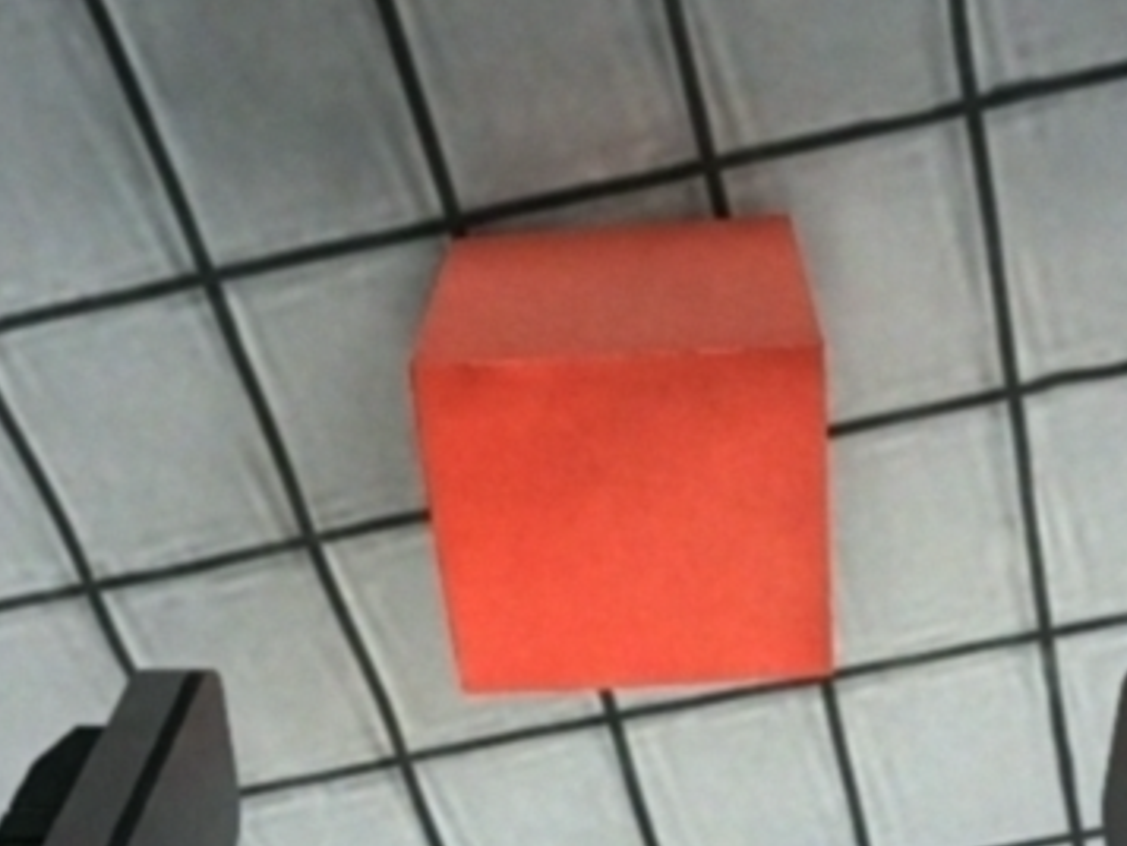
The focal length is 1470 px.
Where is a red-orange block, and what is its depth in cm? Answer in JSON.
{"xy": [639, 430], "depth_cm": 17.9}
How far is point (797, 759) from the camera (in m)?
0.261
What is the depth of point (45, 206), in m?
0.214
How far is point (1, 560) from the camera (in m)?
0.240
